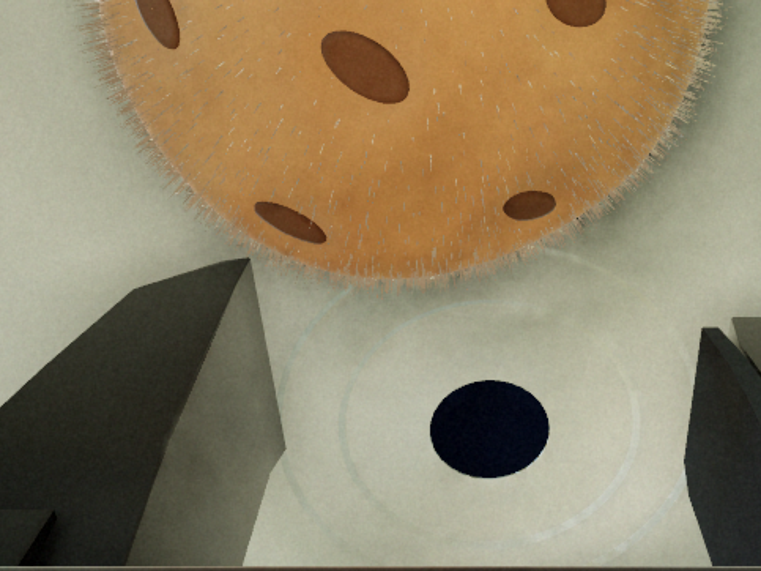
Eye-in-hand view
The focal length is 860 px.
Measured at the fingertips, my distance to the spot at pixel (345,472) is 1.6 inches.
In end-effector coordinates, the vertical delta from the gripper's pointing axis to the spot at pixel (752,175) is 0.7 inches up.
Horizontally, the spot at pixel (752,175) is offset from the gripper to the right.
In the gripper's forward direction, the gap from the tips to the spot at pixel (752,175) measures 0.7 inches.
